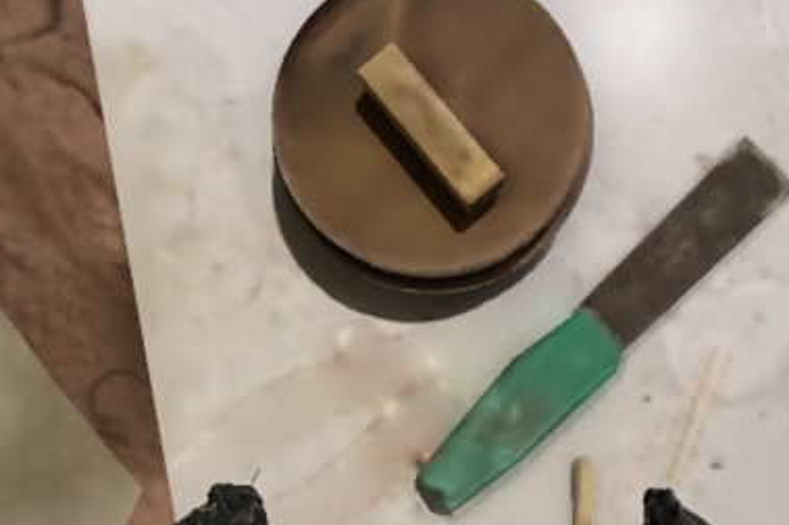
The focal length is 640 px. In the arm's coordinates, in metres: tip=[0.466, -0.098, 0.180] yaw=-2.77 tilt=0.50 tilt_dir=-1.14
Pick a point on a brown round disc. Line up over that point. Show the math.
Brown round disc: at (425, 196)
Where the gripper would land: (465, 409)
Offset right in the image ≈ -0.015 m
Offset up in the image ≈ 0.075 m
Image right, in the arm's axes = (cos(yaw), sin(yaw)) = (cos(-2.77), sin(-2.77)) = (-0.932, -0.363)
Image up, in the arm's axes = (-sin(yaw), cos(yaw)) = (0.363, -0.932)
Move = offset right · image right + offset up · image up = -0.015 · (-0.932, -0.363) + 0.075 · (0.363, -0.932) = (0.041, -0.064) m
Goal = tip + move = (0.466, -0.098) + (0.041, -0.064) = (0.507, -0.162) m
Length of the move = √(0.041² + (-0.064)²) = 0.076 m
Already lined up (within 0.02 m)? 0.076 ≥ 0.02, so no
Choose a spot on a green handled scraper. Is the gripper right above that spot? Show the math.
Green handled scraper: at (511, 417)
Where the gripper would land: (465, 409)
Offset right in the image ≈ 0.017 m
Offset up in the image ≈ -0.001 m
Image right, in the arm's axes = (cos(yaw), sin(yaw)) = (cos(-2.77), sin(-2.77)) = (-0.932, -0.363)
Image up, in the arm's axes = (-sin(yaw), cos(yaw)) = (0.363, -0.932)
Move = offset right · image right + offset up · image up = 0.017 · (-0.932, -0.363) + (-0.001) · (0.363, -0.932) = (-0.016, -0.005) m
Goal = tip + move = (0.466, -0.098) + (-0.016, -0.005) = (0.450, -0.103) m
Length of the move = √((-0.016)² + (-0.005)²) = 0.017 m
Lined up (within 0.02 m)? 0.017 < 0.02, so yes
